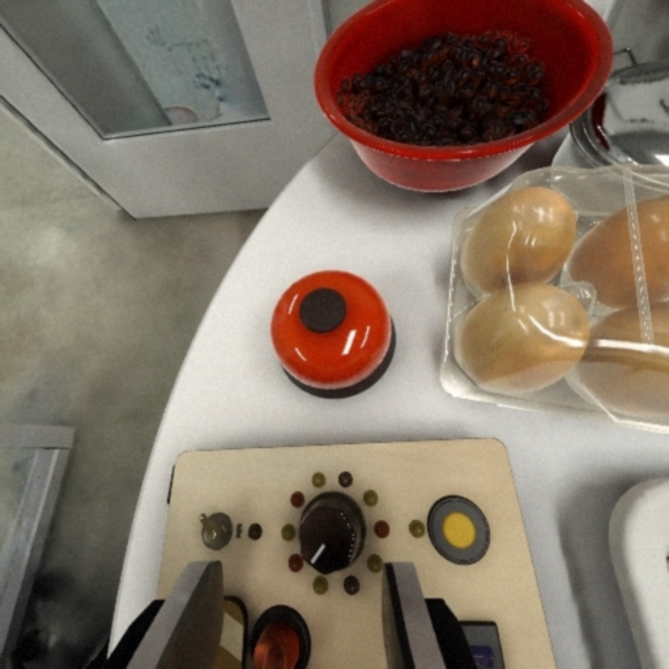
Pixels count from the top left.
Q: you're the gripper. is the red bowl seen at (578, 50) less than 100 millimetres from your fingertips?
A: nope
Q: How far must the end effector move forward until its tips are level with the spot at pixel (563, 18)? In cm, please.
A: 12.9 centimetres
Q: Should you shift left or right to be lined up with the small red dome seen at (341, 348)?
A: right
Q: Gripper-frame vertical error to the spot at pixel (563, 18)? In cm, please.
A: 23.7 centimetres up
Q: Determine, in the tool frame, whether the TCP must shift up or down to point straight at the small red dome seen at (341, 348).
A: up
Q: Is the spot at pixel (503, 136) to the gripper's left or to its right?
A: right
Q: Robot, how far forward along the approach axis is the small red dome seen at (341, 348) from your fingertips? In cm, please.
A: 7.1 centimetres
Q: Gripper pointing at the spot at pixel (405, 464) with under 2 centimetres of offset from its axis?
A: nope
